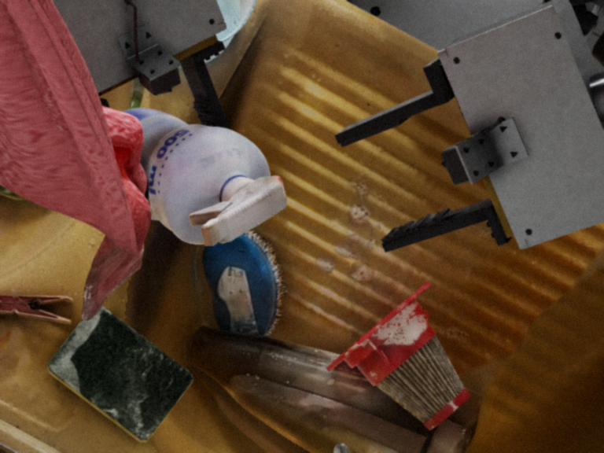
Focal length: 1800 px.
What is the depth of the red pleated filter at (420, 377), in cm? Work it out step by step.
Real size ~ 10.3 cm
Edge pixels: (376, 324), (451, 413)
Size in pixels = sqrt((451 - 376)**2 + (413 - 324)**2) = 116 px
Distance from the camera = focal length * real size / size in pixels = 1800 * 10.3 / 116 = 159.8 cm
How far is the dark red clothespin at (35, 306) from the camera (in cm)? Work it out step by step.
Real size ~ 1.8 cm
Edge pixels: (35, 318), (36, 295)
Size in pixels = sqrt((36 - 35)**2 + (318 - 295)**2) = 23 px
Distance from the camera = focal length * real size / size in pixels = 1800 * 1.8 / 23 = 140.9 cm
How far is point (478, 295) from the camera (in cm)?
159.7
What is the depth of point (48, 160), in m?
1.036
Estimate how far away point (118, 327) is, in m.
1.449
